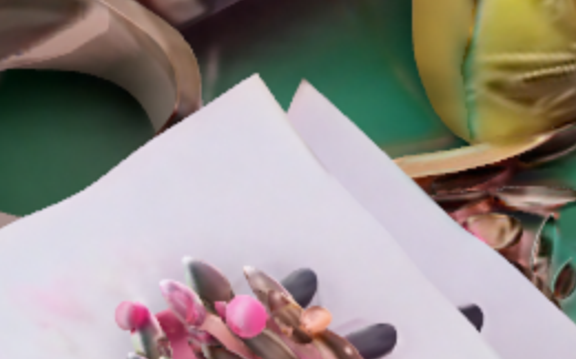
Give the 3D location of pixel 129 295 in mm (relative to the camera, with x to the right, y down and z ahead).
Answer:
(-41, 30, 1137)

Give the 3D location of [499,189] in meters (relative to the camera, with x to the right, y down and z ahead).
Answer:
(0.062, 0.003, 1.288)

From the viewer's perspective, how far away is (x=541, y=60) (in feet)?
4.185

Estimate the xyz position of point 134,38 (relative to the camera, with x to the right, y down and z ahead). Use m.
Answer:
(-0.044, -0.040, 1.266)

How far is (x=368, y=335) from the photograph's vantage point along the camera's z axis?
113.1 cm

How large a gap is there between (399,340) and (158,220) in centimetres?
7.1

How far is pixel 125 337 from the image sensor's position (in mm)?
1130

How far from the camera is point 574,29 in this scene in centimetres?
127.5

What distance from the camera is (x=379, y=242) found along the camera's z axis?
45.05 inches

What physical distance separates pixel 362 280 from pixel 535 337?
0.278 feet

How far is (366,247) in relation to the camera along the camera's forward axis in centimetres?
114.5

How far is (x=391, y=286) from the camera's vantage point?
1141mm

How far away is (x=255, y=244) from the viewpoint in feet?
3.769

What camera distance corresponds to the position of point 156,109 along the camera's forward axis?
128.7cm
